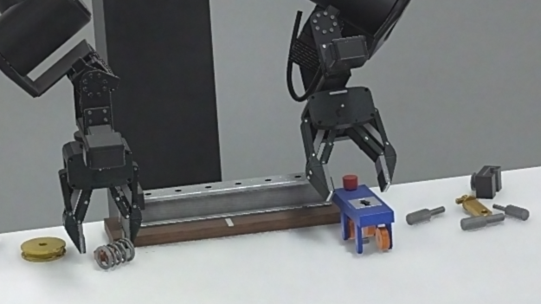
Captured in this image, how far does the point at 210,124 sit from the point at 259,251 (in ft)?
2.19

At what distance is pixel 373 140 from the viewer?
4255 millimetres

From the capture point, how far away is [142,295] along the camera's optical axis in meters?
4.09

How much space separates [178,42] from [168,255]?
2.149 ft

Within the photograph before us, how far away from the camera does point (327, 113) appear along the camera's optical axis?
13.877 ft

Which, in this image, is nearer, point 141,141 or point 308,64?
point 308,64

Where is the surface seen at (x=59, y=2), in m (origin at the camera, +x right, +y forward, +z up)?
(-0.251, 4.100, 0.178)

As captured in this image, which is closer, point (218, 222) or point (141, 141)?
point (218, 222)

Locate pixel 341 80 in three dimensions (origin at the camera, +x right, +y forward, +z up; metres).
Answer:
(0.087, 4.239, 0.087)

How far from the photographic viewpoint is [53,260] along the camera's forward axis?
4.23m

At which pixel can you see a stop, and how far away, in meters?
[490, 187], 4.351 meters

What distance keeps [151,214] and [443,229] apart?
1.192ft

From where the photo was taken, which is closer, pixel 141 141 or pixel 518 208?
pixel 518 208

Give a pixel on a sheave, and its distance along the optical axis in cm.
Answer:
[39,245], 424.7 cm

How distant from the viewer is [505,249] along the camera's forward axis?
417.2 cm

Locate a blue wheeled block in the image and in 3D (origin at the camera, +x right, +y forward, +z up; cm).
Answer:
(358, 210), at (10.7, 418.0, -7.0)

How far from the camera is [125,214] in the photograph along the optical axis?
420.4 cm

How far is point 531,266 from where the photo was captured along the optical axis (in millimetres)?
4111

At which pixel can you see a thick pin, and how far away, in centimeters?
(487, 219), 425.4 centimeters

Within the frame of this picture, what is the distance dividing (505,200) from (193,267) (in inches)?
17.02

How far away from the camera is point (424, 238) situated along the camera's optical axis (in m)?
4.23
